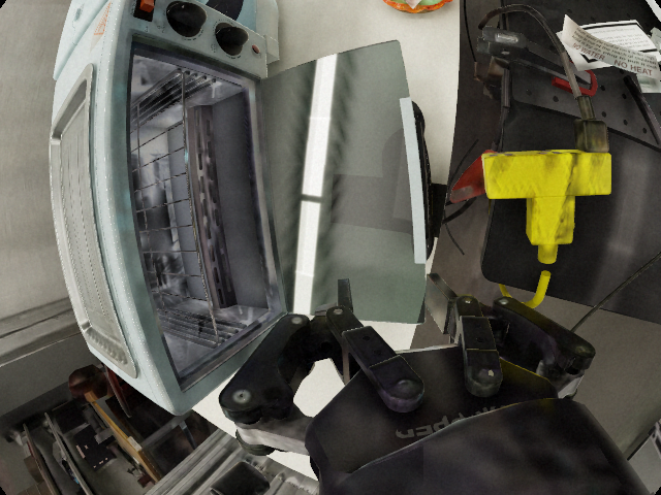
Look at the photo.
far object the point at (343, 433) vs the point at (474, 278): The point at (474, 278)
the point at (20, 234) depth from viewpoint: 22 in
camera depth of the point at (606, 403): 29 in
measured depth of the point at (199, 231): 12 in
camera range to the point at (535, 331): 4 in
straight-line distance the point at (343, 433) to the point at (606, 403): 66 in
